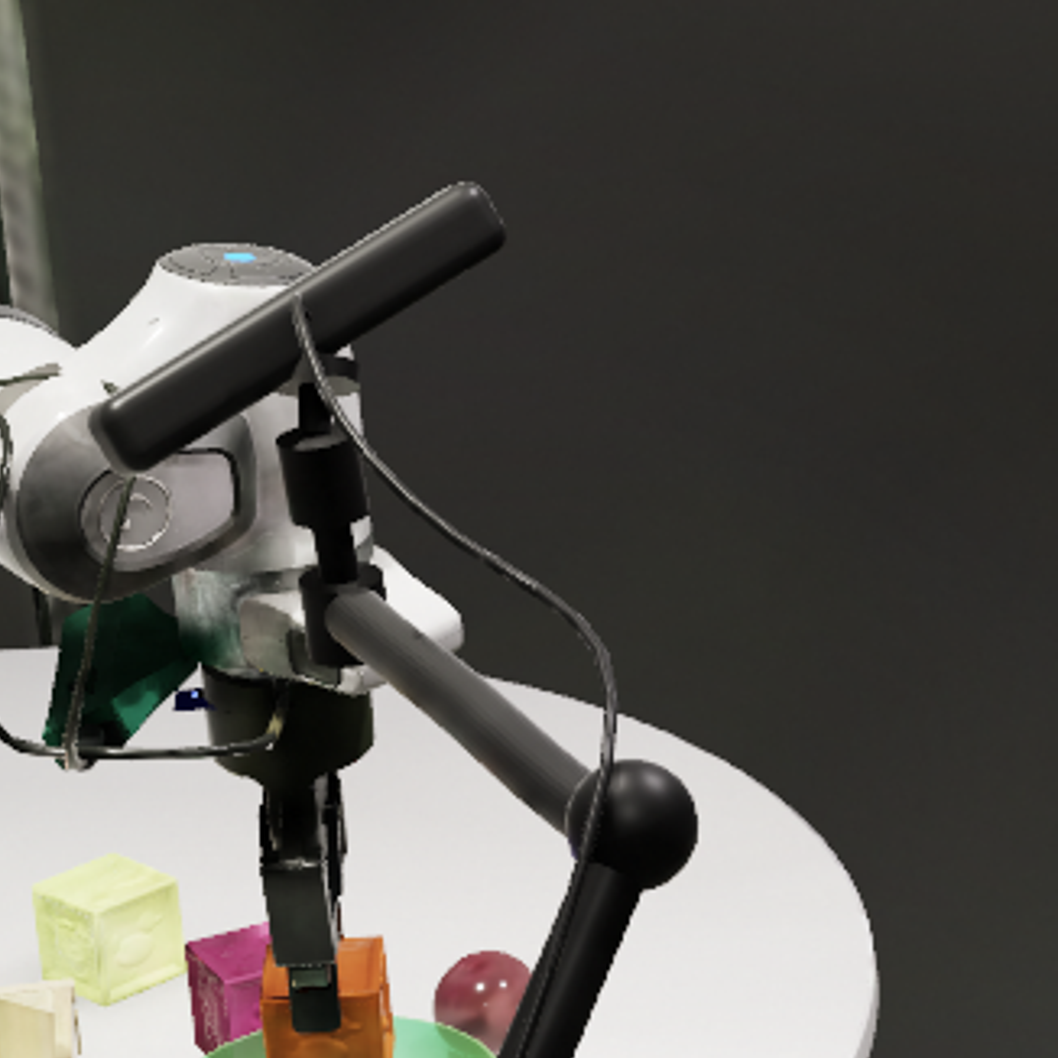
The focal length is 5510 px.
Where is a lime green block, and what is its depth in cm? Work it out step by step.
Position in the image: (98, 926)
Edges: (39, 939), (181, 920)
Apparent span = √((181 − 39)² + (939 − 920)²) = 143 px
Actual span ≈ 7.4 cm
Distance = focal length × actual span / apparent span = 5510 × 7.4 / 143 = 285.1 cm
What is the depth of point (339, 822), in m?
2.444
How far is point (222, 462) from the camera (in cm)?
232.1
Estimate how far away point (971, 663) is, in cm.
358.9
